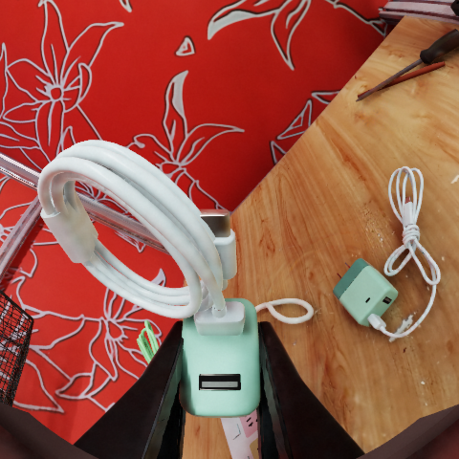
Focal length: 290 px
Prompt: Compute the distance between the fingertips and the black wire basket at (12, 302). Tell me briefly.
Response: Something like 32.1 centimeters.

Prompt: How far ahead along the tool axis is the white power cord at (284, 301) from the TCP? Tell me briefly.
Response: 16.5 centimeters.

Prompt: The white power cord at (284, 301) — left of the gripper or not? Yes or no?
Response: No

